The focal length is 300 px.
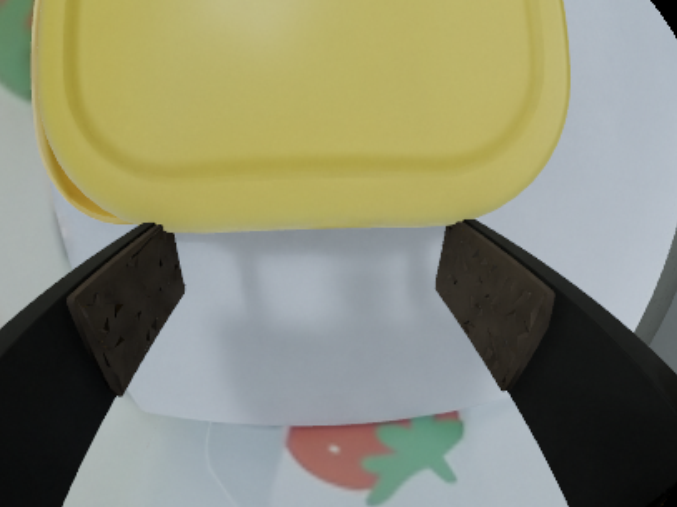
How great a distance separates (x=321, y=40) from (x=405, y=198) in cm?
4.4

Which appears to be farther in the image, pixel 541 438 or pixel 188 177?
pixel 188 177

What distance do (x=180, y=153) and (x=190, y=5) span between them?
1.56 inches

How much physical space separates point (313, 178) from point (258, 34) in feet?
0.126

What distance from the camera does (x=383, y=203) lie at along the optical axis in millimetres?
73

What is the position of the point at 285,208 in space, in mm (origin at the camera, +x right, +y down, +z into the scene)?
(-13, -11, 71)

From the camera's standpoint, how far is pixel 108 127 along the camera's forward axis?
5.7 cm

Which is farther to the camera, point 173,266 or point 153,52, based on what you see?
point 173,266

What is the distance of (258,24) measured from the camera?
0.053 meters

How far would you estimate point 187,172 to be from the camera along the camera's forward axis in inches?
2.59

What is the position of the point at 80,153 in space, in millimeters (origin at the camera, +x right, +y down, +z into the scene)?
(-70, -29, 56)

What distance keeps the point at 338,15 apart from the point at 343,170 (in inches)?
1.54

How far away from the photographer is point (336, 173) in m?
0.070

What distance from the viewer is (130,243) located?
56mm

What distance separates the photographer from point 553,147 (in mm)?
70

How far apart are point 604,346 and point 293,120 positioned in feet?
0.246

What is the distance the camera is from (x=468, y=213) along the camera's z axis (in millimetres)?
77

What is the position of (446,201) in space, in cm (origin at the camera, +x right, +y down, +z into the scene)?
(2.9, -1.4, 7.5)

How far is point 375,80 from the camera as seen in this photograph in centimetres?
6.2

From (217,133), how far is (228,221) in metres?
0.022
